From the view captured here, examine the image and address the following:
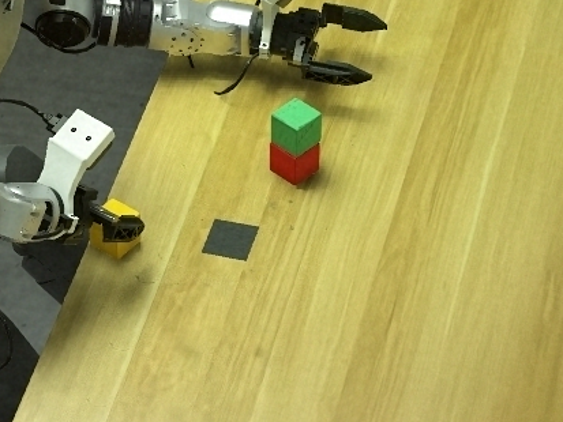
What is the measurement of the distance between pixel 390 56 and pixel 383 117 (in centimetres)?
11.2

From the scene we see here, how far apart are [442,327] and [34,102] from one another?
1623mm

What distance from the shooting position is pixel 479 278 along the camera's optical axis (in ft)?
8.851

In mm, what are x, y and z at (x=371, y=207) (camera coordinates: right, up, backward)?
(98, 4, -2779)

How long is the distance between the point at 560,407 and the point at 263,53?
583mm

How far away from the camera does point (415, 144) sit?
112.51 inches

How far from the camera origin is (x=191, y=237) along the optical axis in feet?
8.994

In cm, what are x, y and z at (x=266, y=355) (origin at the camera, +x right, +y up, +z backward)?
(-1.5, -14.9, -260.9)

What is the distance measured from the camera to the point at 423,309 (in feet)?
8.733

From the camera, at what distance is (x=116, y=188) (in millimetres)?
2799

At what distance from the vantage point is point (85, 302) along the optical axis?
266.5cm

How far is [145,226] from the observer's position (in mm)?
2754

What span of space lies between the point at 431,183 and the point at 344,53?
0.246 metres

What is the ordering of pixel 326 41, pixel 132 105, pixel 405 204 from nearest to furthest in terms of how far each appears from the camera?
pixel 405 204
pixel 326 41
pixel 132 105

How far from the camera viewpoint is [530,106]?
2909 mm

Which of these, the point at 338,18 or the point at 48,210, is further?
the point at 338,18

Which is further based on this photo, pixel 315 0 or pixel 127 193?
pixel 315 0
